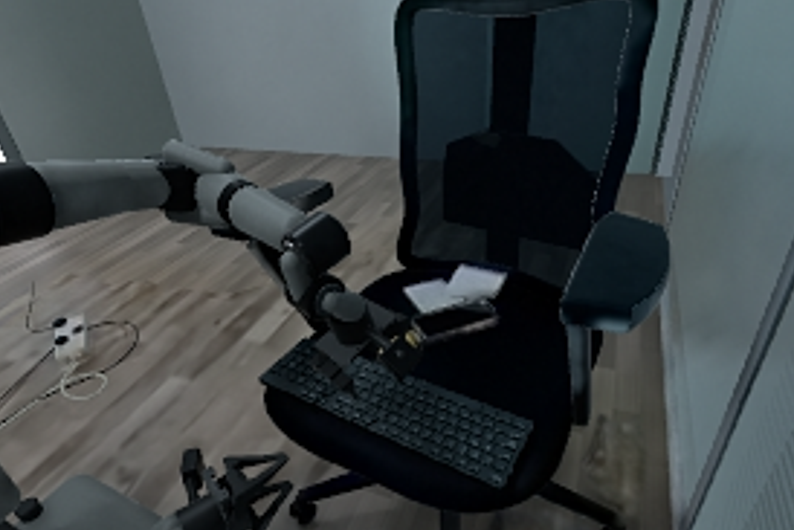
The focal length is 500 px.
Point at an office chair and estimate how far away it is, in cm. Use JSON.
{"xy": [502, 146], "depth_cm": 96.8}
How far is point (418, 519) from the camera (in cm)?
111.6
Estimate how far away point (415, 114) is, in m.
1.025
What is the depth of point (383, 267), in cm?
206.3
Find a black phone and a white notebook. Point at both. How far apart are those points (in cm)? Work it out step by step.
Black phone: at (473, 320), depth ~ 94.4 cm
White notebook: at (488, 285), depth ~ 102.3 cm
Difference in the image plane ~ 7.8 cm
Depth difference = 102.3 - 94.4 = 7.9 cm
Straight-line distance = sqrt(difference in the image plane**2 + depth difference**2) = sqrt(7.8**2 + 7.9**2) = 11.1 cm
